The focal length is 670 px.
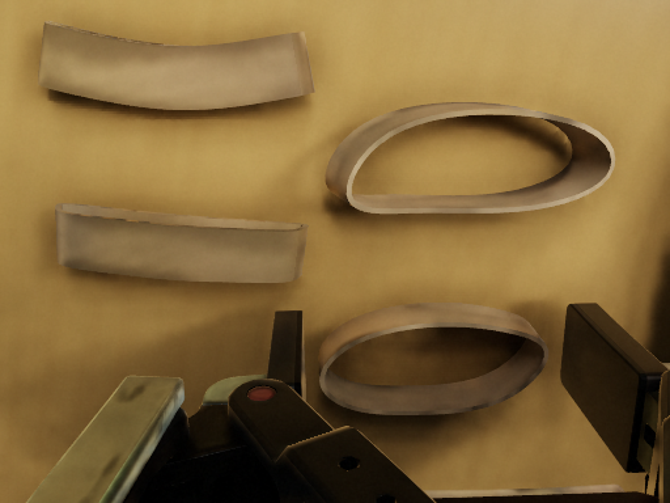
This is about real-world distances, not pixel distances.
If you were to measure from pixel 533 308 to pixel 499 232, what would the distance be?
2.3 centimetres

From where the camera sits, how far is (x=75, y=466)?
0.092 m

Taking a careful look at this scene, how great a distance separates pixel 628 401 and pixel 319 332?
74 mm

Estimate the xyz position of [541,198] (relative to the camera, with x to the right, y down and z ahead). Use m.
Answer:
(0.047, -0.012, 0.154)

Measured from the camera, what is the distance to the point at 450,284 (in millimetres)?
170

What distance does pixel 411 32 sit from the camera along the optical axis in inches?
5.93

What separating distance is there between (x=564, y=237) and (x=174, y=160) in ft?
0.318

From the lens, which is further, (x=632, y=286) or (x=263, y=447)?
(x=632, y=286)

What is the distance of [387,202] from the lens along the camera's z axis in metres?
0.151

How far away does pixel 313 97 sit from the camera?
154mm

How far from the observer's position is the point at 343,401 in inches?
6.46

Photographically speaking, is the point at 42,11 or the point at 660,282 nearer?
the point at 42,11

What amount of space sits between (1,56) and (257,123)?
0.189 ft

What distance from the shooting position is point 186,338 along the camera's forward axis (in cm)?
17.1

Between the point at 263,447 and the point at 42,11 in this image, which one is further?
the point at 42,11

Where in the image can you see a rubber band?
(492, 381)

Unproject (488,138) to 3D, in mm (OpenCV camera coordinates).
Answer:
(36, -27, 159)

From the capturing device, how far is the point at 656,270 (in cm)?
17.1
